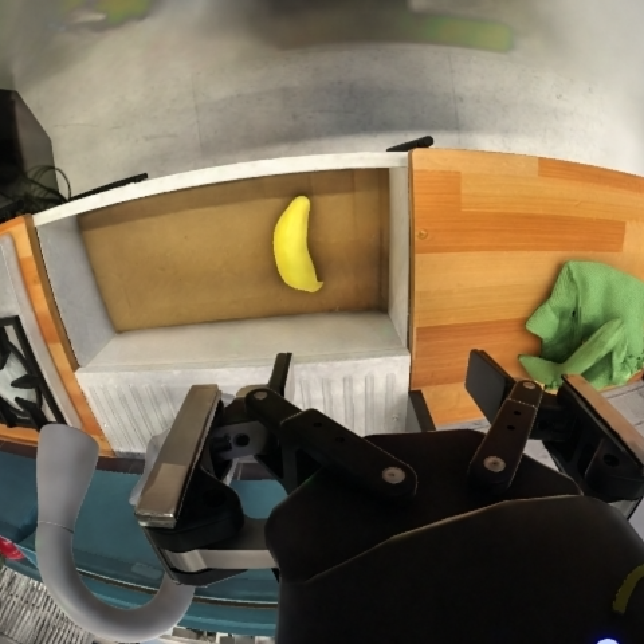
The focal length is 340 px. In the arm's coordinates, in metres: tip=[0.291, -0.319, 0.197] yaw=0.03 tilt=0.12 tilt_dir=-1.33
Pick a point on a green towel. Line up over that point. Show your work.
Green towel: pixel (577, 317)
Where the gripper would land: (348, 262)
Offset right in the picture ~ 0.191 m
Offset up in the picture ~ -0.009 m
Picture right, in the arm's axes = (cos(yaw), sin(yaw)) = (cos(0.03), sin(0.03)) = (1.000, 0.030)
Picture up, in the arm's axes = (-sin(yaw), cos(yaw)) = (-0.030, 1.000)
Move = offset right * picture right + offset up * picture up = 0.191 * (1.000, 0.030) + (-0.009) * (-0.030, 1.000) = (0.191, -0.003) m
New position = tip + move = (0.291, -0.319) + (0.191, -0.003) = (0.482, -0.322) m
Length of the move = sqrt(0.191**2 + (-0.003)**2) = 0.191 m
Lined up before moving (within 0.02 m)? 0.191 >= 0.02, so no
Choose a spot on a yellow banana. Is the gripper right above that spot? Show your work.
Yellow banana: pixel (301, 267)
Where the gripper would land: (348, 262)
Offset right in the picture ~ -0.046 m
Offset up in the picture ~ 0.002 m
Picture right, in the arm's axes = (cos(yaw), sin(yaw)) = (cos(0.03), sin(0.03)) = (1.000, 0.030)
Picture up, in the arm's axes = (-sin(yaw), cos(yaw)) = (-0.030, 1.000)
Move = offset right * picture right + offset up * picture up = -0.046 * (1.000, 0.030) + 0.002 * (-0.030, 1.000) = (-0.046, 0.001) m
New position = tip + move = (0.291, -0.319) + (-0.046, 0.001) = (0.245, -0.318) m
Length of the move = sqrt((-0.046)**2 + 0.001**2) = 0.046 m
Lined up (within 0.02 m)? 0.046 >= 0.02, so no
